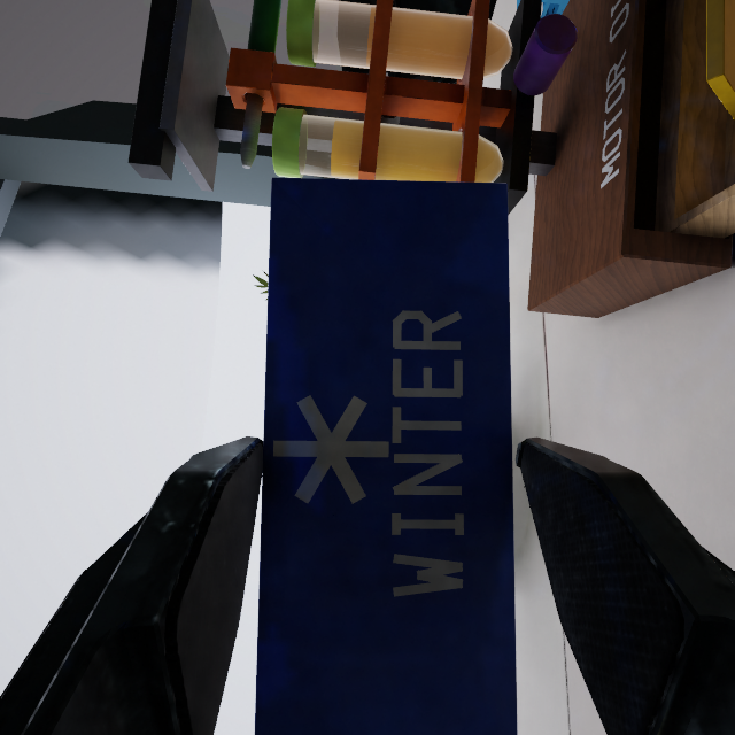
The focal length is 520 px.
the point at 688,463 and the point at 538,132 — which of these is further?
the point at 538,132

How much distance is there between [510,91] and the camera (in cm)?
26.1

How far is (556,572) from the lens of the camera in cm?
8.4

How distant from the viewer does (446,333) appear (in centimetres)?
10.2

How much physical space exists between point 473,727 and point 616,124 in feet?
0.774

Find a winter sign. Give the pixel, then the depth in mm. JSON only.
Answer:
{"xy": [346, 395], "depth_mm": 100}

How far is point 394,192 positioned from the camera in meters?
0.105

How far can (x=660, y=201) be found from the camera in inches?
8.78

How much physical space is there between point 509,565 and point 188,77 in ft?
0.859

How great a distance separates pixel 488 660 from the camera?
9.6 centimetres

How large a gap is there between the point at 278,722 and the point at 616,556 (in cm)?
6.9

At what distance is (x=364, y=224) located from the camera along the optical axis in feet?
0.341

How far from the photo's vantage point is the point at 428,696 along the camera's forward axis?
95 mm

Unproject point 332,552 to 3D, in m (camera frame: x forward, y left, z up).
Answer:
(0.097, 0.007, -0.035)

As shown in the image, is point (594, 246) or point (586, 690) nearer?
point (594, 246)

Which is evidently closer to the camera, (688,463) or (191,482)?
(191,482)

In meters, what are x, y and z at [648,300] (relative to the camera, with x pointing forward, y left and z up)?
(0.274, -0.148, 0.035)

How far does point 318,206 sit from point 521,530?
39.0 cm
